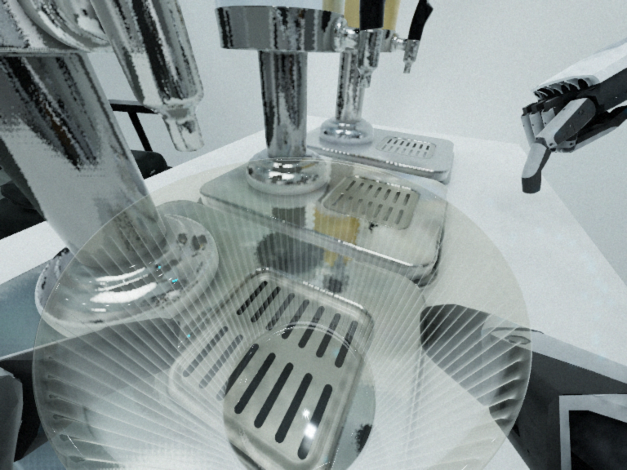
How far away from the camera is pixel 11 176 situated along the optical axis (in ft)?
0.372

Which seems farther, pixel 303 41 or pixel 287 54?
pixel 287 54

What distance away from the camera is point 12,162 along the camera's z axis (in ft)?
0.352

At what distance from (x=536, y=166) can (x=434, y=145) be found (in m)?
0.255

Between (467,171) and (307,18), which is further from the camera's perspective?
(467,171)

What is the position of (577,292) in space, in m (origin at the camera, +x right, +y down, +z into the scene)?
(0.245, 0.053, 0.219)

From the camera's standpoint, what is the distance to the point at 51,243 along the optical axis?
0.820ft

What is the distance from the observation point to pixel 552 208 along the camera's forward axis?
0.339 meters

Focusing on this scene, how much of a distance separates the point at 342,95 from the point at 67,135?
1.422ft

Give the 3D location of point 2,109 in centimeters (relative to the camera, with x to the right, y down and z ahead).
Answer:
(-12.5, -5.0, 9.5)

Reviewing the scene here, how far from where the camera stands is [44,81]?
9.8cm

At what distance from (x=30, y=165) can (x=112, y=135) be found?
35 millimetres

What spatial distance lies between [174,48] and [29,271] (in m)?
0.240

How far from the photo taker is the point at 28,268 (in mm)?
222

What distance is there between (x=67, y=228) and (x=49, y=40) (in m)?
0.097

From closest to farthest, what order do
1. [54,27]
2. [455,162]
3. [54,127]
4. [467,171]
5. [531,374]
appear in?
[531,374]
[54,27]
[54,127]
[467,171]
[455,162]

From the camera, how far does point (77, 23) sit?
0.224ft

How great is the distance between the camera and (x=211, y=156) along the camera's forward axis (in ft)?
1.497

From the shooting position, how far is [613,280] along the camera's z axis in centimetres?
23.3

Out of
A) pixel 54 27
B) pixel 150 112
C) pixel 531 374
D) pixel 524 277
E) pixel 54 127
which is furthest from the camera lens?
pixel 150 112

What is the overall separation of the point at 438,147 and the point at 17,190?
106.3cm

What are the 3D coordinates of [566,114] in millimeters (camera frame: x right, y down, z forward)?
(247, -117, 230)

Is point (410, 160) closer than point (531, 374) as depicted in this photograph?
No
